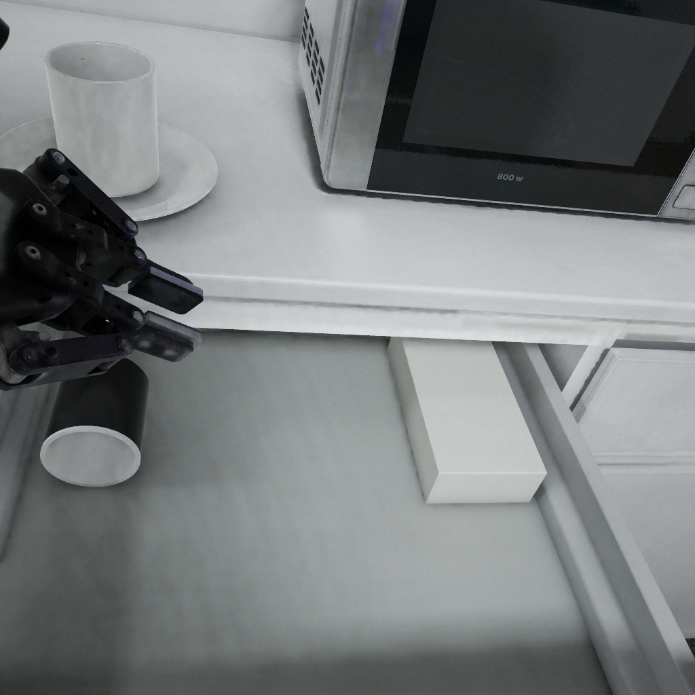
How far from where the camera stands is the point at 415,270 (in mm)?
558

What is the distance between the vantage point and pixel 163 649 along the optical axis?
0.482 m

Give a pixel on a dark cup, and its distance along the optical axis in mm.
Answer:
(105,423), 529 mm

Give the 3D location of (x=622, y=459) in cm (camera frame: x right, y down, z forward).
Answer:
(32.5, 13.3, 76.6)

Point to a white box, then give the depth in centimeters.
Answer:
[436,387], 67.0 centimeters

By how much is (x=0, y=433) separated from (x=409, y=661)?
0.383 m

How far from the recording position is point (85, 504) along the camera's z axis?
1.830 ft

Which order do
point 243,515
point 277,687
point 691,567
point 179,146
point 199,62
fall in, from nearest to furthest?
point 277,687 → point 243,515 → point 179,146 → point 199,62 → point 691,567

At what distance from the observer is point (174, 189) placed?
575 millimetres

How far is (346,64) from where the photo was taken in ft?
1.747

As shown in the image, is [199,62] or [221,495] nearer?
[221,495]

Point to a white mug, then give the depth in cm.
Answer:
[92,103], 48.8 cm

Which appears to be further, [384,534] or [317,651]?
[384,534]

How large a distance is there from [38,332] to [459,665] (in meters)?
0.409

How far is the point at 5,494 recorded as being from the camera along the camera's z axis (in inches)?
20.72

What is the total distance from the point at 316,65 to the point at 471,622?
532 mm

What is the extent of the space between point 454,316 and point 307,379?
0.641 ft

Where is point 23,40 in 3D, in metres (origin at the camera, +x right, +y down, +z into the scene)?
(-0.386, -0.366, 0.774)

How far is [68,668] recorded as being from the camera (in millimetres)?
462

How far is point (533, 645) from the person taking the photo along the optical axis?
53.5cm
